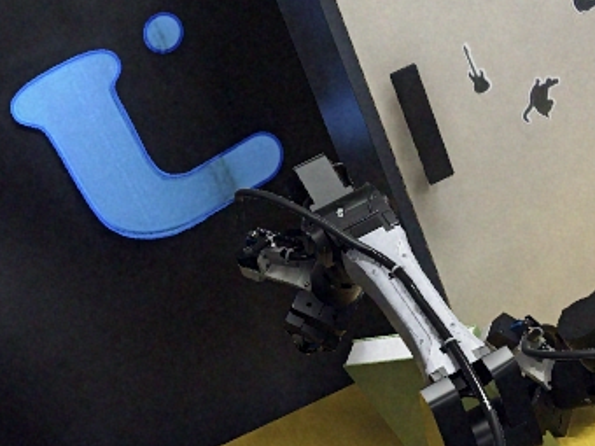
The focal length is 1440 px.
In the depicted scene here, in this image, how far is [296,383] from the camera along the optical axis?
2199mm

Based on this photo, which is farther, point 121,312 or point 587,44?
point 121,312

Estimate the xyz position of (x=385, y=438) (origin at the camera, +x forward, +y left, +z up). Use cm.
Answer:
(200.7, -12.3, -30.1)

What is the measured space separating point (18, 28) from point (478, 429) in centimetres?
87.0

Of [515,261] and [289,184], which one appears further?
[515,261]

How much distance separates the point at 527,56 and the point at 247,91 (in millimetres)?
507

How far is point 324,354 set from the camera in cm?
218.9

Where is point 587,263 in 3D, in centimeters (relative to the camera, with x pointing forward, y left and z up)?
(172.8, -34.4, -4.8)

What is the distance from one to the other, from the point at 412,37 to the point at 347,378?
792mm

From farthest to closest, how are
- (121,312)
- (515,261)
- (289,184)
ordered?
1. (121,312)
2. (515,261)
3. (289,184)

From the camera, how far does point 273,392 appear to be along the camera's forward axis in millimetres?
2196

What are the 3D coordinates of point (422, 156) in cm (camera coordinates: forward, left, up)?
(158.1, -13.6, 7.2)

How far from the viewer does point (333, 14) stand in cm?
153.3

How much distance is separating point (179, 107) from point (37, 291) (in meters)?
0.325

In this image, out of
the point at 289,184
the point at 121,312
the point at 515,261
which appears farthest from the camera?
the point at 121,312

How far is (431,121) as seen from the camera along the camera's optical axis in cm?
156.8

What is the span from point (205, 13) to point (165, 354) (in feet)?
1.669

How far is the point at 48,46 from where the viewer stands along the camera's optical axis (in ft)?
6.184

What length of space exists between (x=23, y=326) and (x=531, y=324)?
0.782 meters

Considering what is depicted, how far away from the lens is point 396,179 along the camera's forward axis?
162.4cm

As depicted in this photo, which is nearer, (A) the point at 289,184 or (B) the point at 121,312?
(A) the point at 289,184

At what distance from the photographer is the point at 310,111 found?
80.35 inches

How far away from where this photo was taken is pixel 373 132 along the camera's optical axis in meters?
1.595
